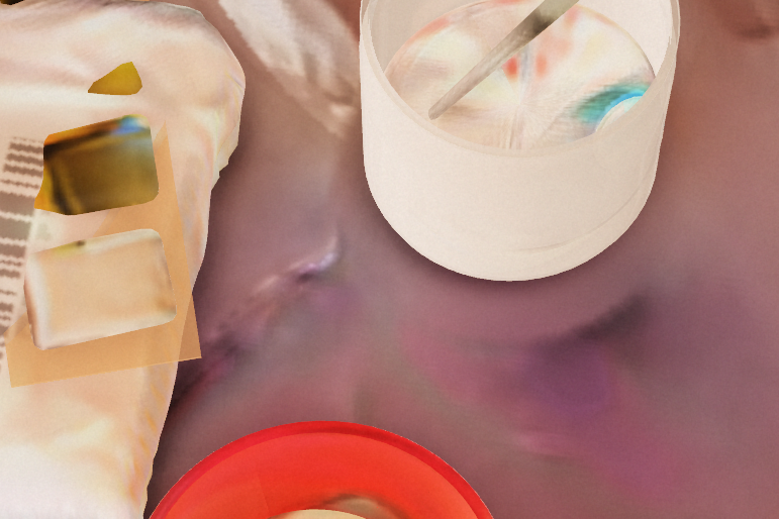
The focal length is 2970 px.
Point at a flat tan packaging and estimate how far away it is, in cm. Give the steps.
Pixel: (129, 294)
Opposite edges: (28, 257), (182, 233)
Apparent size = sqrt((182 - 28)^2 + (257 - 233)^2) = 156 px
Physical size: about 4.5 cm
Depth = focal length * physical size / apparent size = 2970 * 4.5 / 156 = 85.7 cm
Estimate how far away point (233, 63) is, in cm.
90.4
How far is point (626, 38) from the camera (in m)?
0.898
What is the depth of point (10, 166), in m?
0.868
